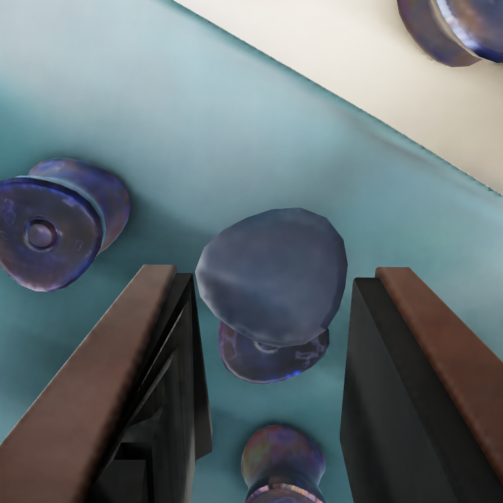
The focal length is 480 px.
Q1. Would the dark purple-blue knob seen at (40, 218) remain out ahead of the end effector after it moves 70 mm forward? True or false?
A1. false

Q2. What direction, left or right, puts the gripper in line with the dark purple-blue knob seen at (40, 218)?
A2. left

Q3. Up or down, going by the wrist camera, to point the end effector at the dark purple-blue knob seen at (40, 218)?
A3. up

